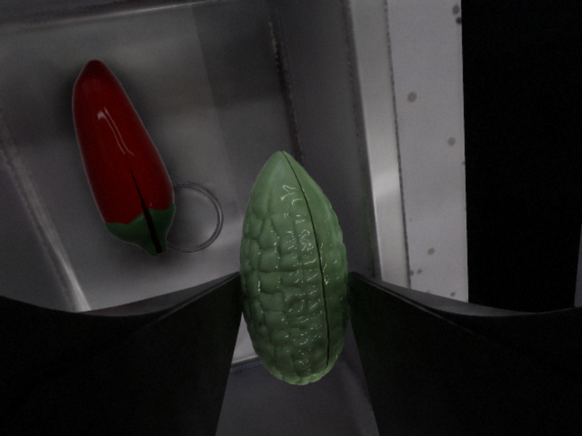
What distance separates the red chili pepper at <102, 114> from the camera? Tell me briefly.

The z-distance from the camera to the red chili pepper at <102, 114> is 11.6 cm.

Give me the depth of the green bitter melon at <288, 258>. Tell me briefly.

The camera sees the green bitter melon at <288, 258> at a depth of 9.1 cm.

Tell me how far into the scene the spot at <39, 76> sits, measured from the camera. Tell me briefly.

The z-distance from the camera to the spot at <39, 76> is 13.2 cm.

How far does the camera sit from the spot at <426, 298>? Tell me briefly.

The spot at <426, 298> has a depth from the camera of 6.2 cm.

